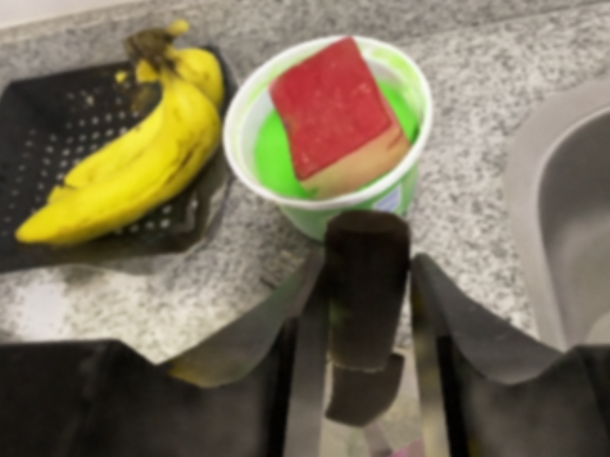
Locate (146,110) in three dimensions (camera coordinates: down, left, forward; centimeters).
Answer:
(-11.4, 14.9, 54.1)

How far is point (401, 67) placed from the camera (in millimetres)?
380

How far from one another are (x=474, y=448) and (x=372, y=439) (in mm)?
237

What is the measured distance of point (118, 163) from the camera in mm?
485

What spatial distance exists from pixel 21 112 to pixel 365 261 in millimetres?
522

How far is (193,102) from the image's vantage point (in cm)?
40.4

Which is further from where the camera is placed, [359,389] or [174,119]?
[174,119]

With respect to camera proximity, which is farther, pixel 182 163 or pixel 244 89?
pixel 182 163

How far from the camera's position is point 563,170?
18.06 inches

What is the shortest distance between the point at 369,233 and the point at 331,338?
5.0cm

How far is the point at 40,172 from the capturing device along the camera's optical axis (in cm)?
53.5

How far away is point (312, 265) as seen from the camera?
13.3cm

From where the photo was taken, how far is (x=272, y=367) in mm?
87

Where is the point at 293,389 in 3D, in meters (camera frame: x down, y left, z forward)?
(0.026, 0.001, 0.090)

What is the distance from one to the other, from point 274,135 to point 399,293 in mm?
292

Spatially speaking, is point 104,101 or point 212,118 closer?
point 212,118

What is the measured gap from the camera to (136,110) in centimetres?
54.3
